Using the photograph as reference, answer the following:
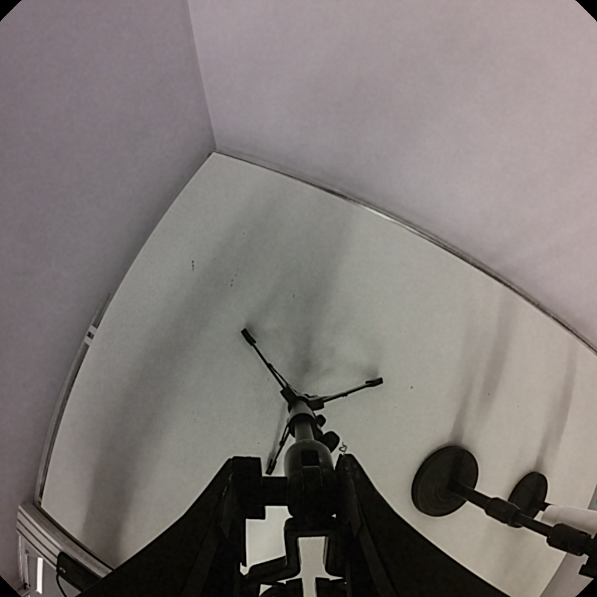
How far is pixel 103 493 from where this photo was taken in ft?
0.87

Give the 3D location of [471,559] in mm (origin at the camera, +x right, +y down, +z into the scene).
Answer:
(294, 442, 260)

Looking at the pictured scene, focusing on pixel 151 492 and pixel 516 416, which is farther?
pixel 516 416

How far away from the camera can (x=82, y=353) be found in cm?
34.5

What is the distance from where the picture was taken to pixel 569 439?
0.32 m

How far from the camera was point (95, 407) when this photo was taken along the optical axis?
0.988 feet

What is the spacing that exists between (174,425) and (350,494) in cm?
31.5

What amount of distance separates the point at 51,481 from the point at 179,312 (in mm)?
376

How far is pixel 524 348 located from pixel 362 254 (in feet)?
1.09

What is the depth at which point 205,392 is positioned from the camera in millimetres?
323

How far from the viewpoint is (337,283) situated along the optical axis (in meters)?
0.37

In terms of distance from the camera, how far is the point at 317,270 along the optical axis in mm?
376

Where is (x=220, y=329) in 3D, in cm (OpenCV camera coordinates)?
(-9.9, 3.9, 34.6)

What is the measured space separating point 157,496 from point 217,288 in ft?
0.99

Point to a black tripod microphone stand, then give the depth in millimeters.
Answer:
[308, 487], 71 millimeters

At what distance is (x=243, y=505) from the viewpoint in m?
0.07

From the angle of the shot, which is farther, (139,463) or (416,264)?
(416,264)
